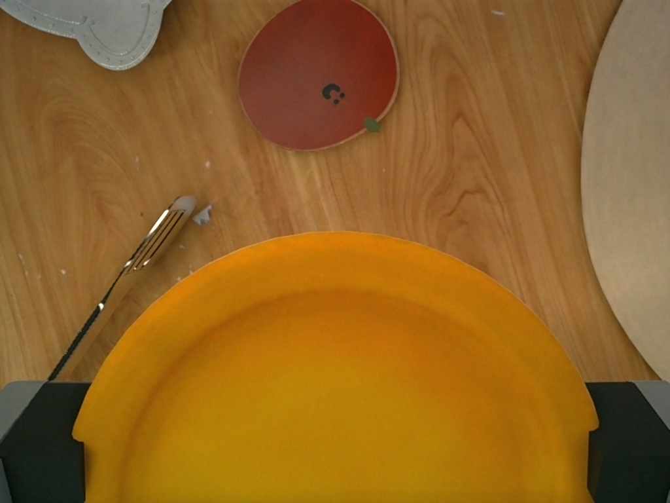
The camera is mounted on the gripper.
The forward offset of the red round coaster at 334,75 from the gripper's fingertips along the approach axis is 27.7 centimetres.
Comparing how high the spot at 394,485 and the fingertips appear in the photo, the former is lower.
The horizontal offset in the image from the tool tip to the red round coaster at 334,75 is 0.1 centimetres left.
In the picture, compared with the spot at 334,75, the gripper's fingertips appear lower.
